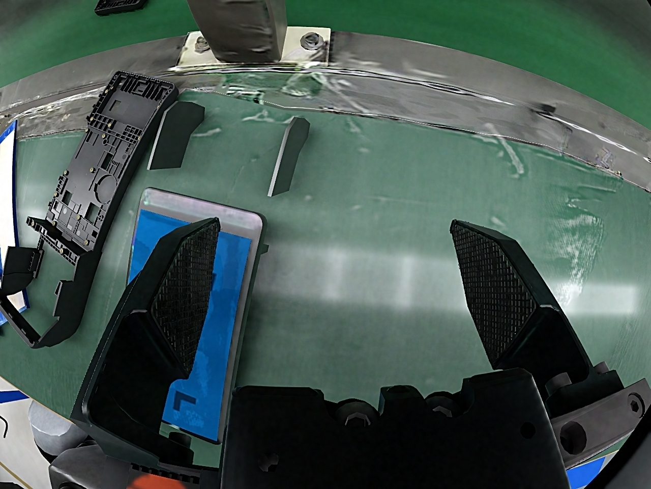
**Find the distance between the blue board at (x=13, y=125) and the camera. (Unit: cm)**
That's 19.8 centimetres.

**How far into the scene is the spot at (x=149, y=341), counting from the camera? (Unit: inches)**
The camera is 2.4 inches from the spot at (x=149, y=341).

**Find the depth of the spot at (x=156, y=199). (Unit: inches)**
The spot at (x=156, y=199) sits about 6.0 inches away.

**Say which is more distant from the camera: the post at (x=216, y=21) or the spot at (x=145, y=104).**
The more distant is the spot at (x=145, y=104).

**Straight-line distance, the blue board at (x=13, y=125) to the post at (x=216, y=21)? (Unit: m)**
Roughly 0.279 metres in a straight line.

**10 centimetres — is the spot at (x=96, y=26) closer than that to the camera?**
No.

